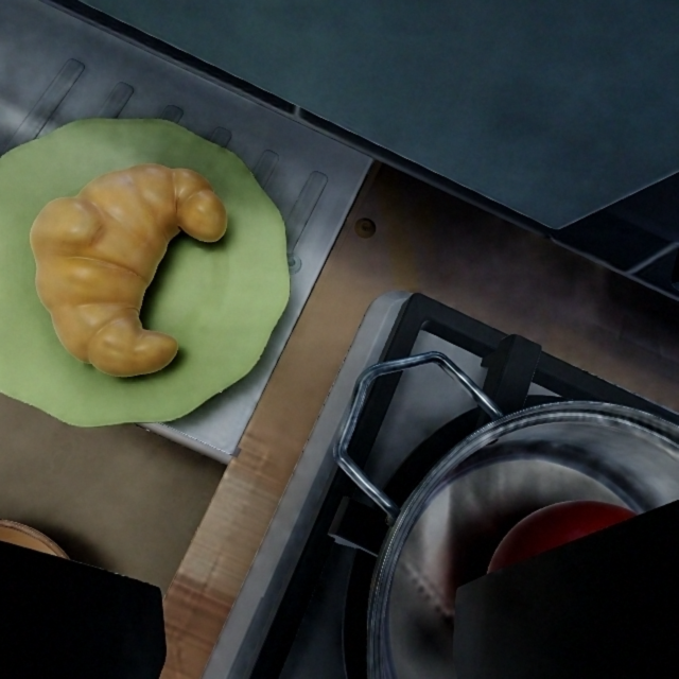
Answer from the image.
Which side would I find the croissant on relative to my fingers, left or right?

left

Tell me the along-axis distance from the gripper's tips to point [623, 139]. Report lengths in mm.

about 47 millimeters

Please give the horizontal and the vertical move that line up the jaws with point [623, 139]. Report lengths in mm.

58 millimeters right, 67 millimeters up

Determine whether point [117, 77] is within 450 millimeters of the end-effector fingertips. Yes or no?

yes

